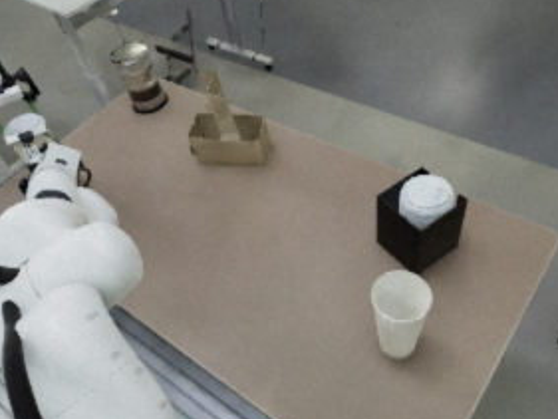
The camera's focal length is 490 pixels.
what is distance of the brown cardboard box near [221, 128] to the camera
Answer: 1.1 meters
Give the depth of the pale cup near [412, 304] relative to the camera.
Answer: 0.8 meters
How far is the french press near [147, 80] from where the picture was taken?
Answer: 1.3 meters
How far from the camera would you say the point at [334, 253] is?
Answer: 1.0 meters
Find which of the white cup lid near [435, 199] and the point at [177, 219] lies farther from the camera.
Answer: The point at [177, 219]
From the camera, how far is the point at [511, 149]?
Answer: 2.3 meters
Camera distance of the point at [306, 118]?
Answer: 2.7 meters
